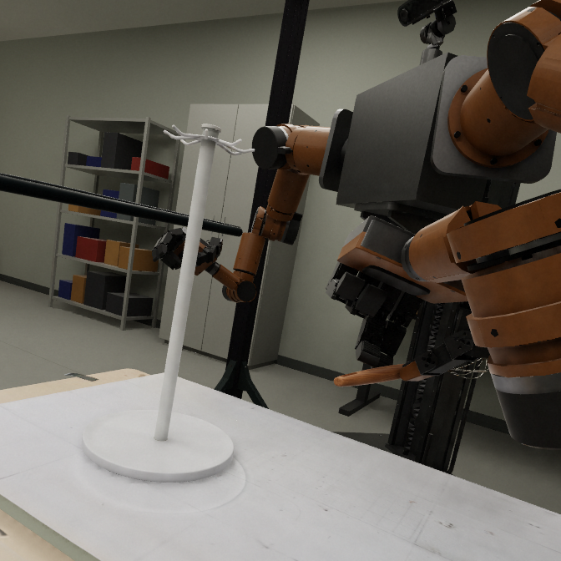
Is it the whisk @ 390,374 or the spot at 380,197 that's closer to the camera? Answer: The whisk @ 390,374
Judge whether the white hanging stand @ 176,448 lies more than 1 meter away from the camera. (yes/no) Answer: No
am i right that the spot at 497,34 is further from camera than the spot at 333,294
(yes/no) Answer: Yes
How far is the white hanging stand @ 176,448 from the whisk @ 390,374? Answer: 0.299 meters
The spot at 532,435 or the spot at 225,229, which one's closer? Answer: The spot at 532,435
